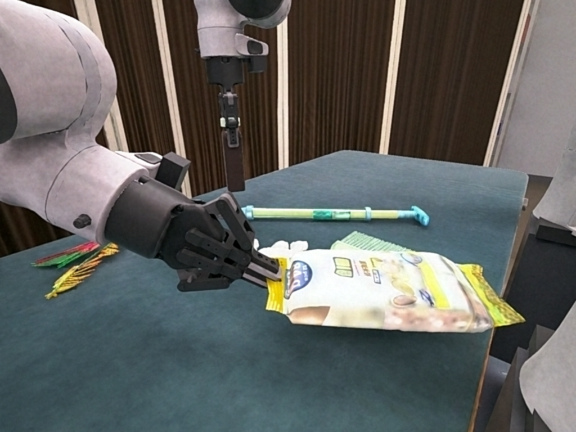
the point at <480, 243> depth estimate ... 556 millimeters
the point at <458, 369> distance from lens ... 309 millimeters
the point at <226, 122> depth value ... 584 millimeters
